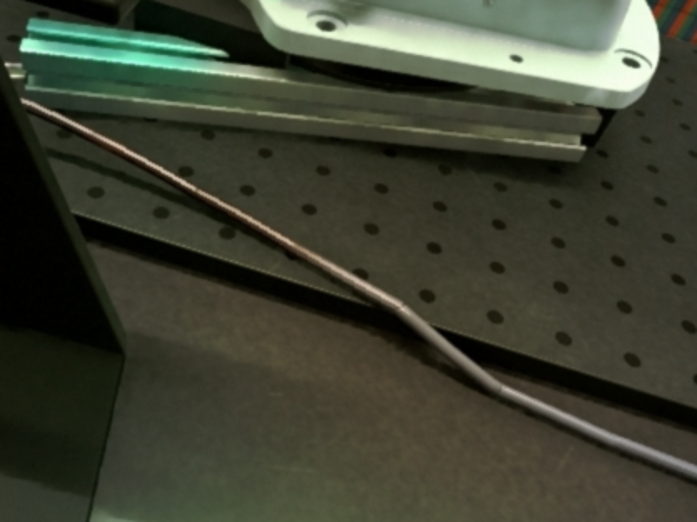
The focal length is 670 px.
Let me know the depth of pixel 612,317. about 25.9 cm
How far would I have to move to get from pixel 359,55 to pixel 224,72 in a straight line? about 5.4 cm
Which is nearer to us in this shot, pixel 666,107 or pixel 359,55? pixel 359,55
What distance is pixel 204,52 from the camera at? about 27.2 cm
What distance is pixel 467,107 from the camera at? about 29.1 cm
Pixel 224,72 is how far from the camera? about 26.3 cm
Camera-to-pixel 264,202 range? about 25.7 cm
